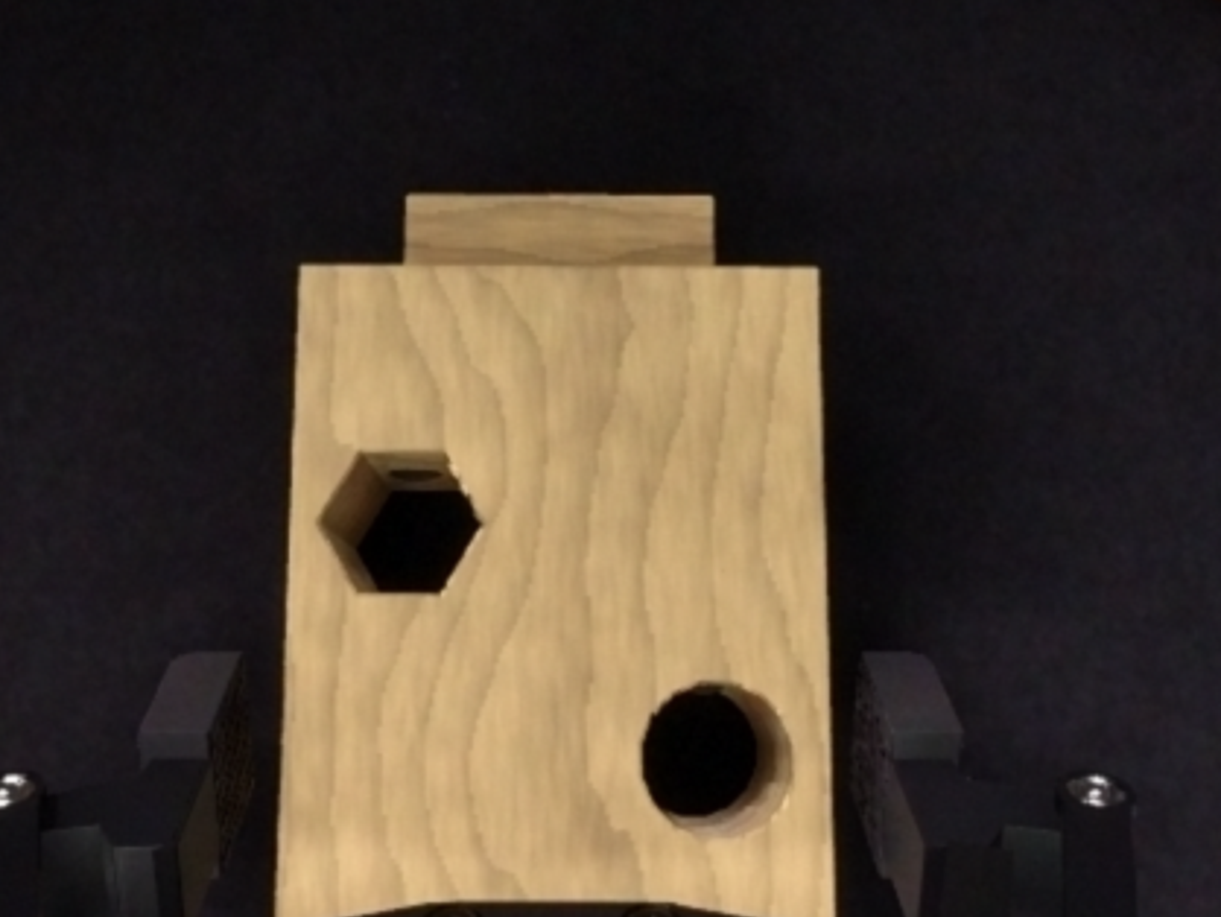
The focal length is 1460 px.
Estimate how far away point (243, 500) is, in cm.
19.0
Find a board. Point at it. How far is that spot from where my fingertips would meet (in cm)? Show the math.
Where the fingertips would meet: pixel (551, 726), depth ≈ 17.1 cm
Board: pixel (538, 398), depth ≈ 16.1 cm
Forward = object depth - fingertip depth = 16.1 - 17.1 = -1.0 cm
Right of the fingertips ≈ -0.1 cm
Down from the fingertips ≈ -3.8 cm
Total distance = √(forward² + right² + down²) = √((-1.0)² + (-0.1)² + (-3.8)²) = 3.9 cm
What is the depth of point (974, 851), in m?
0.138
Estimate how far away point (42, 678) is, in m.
0.186
